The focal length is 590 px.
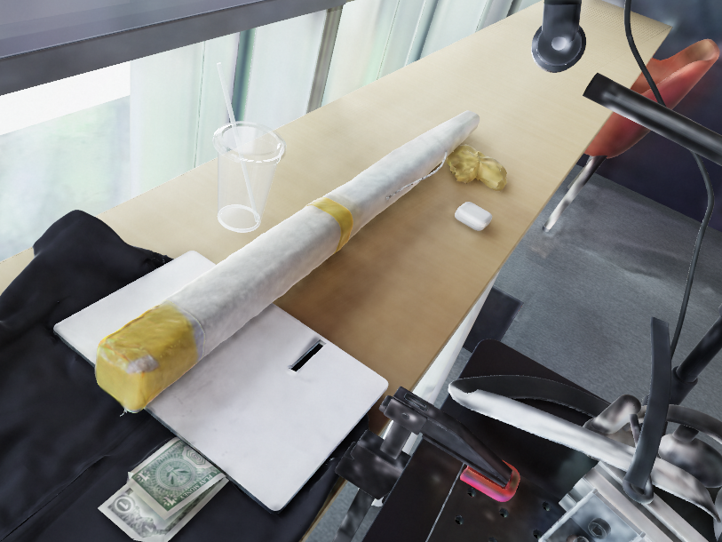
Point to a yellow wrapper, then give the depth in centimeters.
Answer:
(465,166), 107.8 centimeters

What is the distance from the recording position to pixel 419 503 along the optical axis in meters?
0.427

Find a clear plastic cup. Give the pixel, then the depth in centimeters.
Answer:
[242,205], 77.7 centimeters

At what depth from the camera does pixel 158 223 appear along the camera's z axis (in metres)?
0.785

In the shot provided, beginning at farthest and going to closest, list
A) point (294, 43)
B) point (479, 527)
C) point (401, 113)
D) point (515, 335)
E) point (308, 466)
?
1. point (515, 335)
2. point (401, 113)
3. point (294, 43)
4. point (308, 466)
5. point (479, 527)

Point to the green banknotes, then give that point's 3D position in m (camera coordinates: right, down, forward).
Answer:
[162,478], at (-0.168, 0.175, 0.494)

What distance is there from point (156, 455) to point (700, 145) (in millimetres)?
484

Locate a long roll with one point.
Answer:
(159, 356)

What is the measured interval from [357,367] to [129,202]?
40.4cm

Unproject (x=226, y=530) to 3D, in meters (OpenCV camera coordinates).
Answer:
(-0.110, 0.212, 0.480)

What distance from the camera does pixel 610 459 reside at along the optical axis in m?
0.430

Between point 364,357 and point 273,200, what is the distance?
31.5cm

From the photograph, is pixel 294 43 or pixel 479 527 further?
pixel 294 43

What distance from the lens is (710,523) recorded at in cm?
48.1

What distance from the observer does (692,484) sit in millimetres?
435

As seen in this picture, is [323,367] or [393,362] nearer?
[323,367]

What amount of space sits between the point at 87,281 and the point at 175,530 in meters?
0.303

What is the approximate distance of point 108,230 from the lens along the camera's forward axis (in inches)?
26.05

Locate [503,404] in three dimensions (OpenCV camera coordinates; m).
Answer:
(0.112, 0.105, 0.473)

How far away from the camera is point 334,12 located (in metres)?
1.121

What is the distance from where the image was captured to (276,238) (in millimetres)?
696
